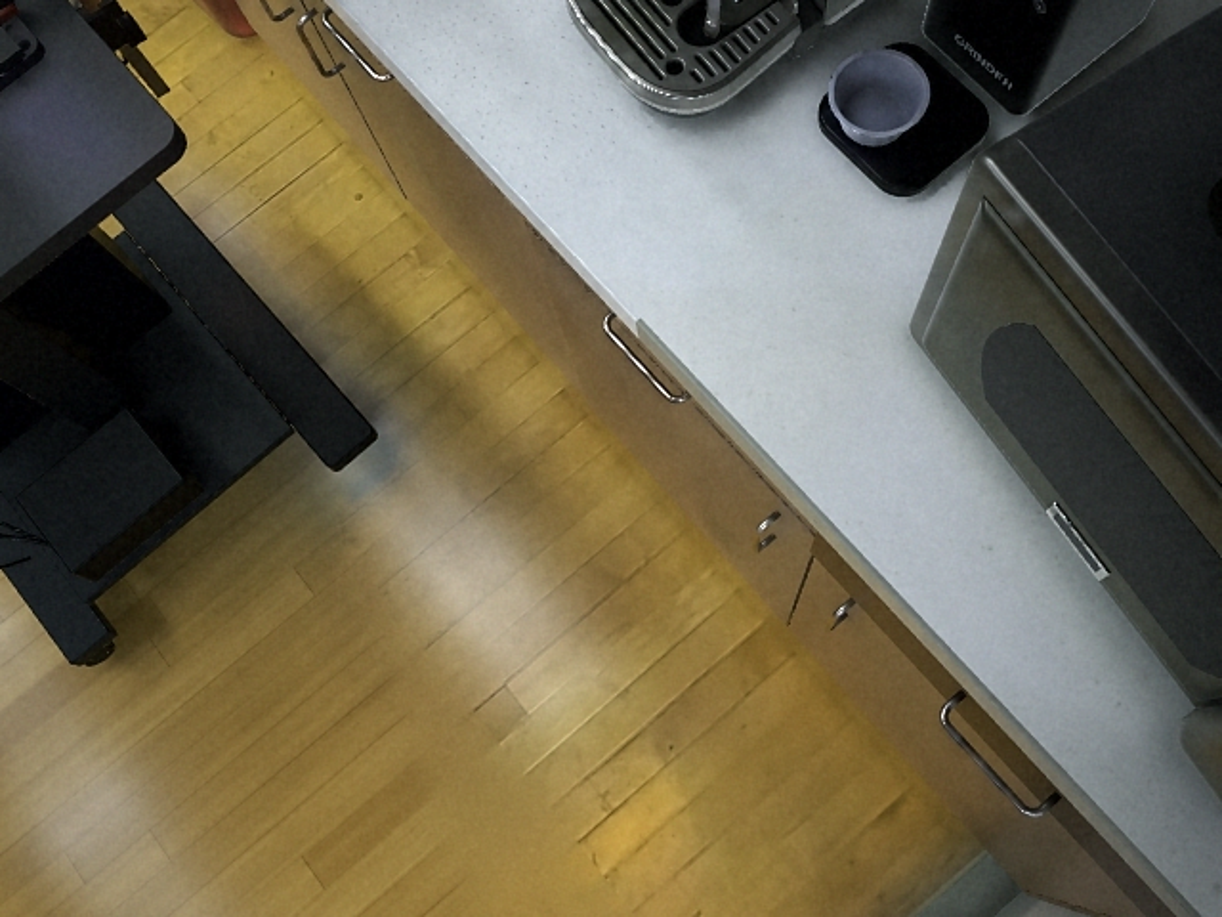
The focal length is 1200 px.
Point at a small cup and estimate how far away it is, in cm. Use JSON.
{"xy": [877, 90], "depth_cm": 94.9}
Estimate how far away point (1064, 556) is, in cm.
85.3
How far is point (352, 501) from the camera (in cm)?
181.6
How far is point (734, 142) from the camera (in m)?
0.967
